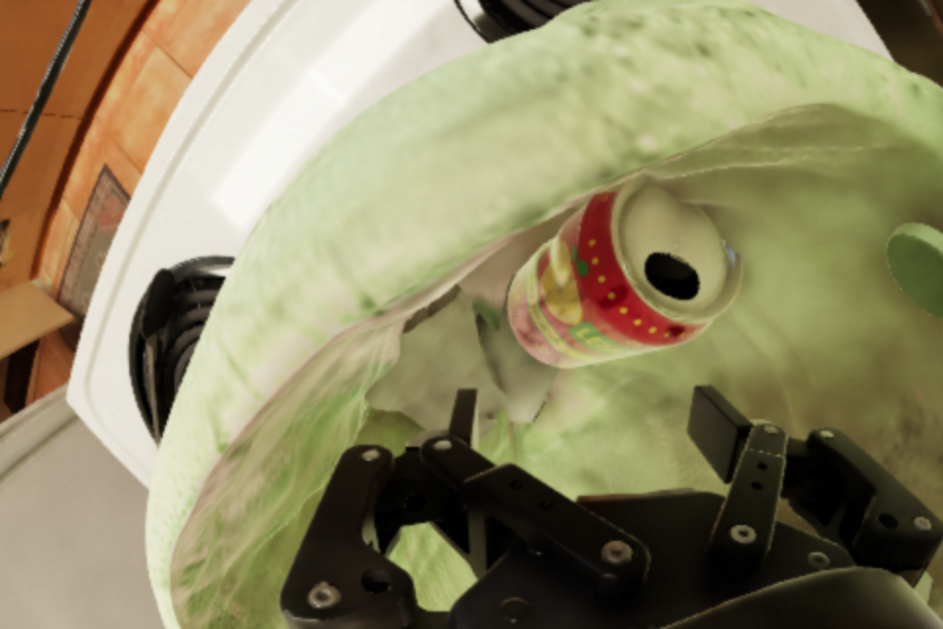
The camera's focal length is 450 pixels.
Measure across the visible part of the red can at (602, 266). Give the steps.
True size ≈ 6.3 cm
Endpoints: (562, 223), (675, 346)
Size in the image = √((675 − 562)² + (346 − 223)²) = 167 px
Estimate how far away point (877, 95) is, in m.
0.052
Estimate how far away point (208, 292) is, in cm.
26.5
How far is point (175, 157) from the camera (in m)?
0.239
